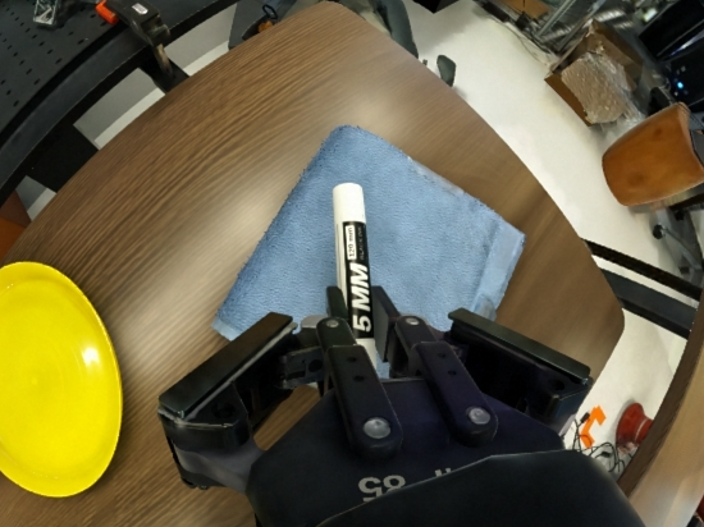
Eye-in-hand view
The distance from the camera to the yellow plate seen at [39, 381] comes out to 0.174 metres.
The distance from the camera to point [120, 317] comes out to 0.203 metres.
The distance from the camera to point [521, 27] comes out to 1.308 metres.
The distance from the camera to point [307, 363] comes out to 0.118 metres.
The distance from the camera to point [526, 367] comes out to 0.105 metres.
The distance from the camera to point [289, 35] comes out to 0.270 metres.
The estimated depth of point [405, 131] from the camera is 0.269 metres.
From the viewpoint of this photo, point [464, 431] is 0.072 metres away.
